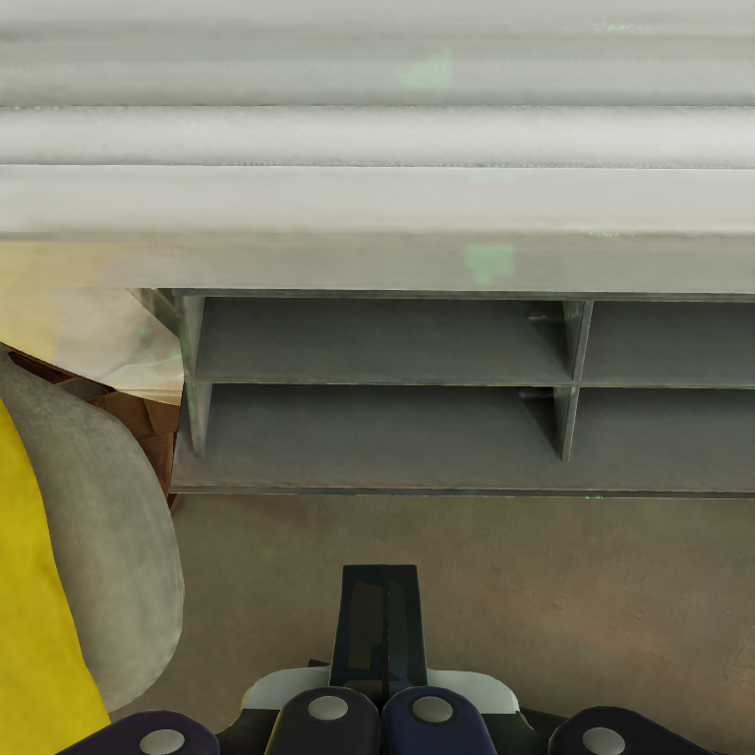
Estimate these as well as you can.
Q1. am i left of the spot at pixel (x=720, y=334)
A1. Yes

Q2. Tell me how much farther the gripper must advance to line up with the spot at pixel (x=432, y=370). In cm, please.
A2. About 4.1 centimeters

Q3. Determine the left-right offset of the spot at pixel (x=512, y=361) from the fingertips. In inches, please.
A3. 1.1 inches to the right

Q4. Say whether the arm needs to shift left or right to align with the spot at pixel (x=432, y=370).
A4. Right

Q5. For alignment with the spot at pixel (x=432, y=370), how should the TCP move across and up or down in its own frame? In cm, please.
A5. 1.1 centimeters to the right; 3.3 centimeters up

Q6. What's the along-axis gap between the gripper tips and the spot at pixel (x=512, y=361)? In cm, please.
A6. About 4.3 centimeters

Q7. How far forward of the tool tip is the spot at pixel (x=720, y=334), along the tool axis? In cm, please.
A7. About 4.8 centimeters

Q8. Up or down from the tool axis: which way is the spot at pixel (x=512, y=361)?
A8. Up

